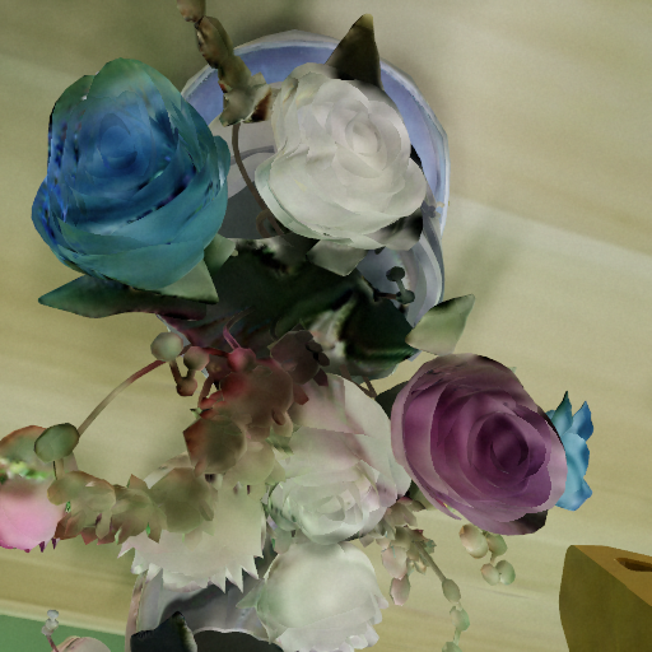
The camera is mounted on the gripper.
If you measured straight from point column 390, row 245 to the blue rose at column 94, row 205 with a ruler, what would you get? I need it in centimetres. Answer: 6.2 centimetres.
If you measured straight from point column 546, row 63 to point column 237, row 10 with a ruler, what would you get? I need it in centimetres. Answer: 11.0 centimetres.
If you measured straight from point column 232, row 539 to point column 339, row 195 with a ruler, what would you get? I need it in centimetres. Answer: 7.7 centimetres.
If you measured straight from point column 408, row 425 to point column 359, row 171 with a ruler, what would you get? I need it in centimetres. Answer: 5.5 centimetres.
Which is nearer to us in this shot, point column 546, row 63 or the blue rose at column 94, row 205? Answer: The blue rose at column 94, row 205.
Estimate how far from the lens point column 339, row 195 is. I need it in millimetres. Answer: 152 millimetres.
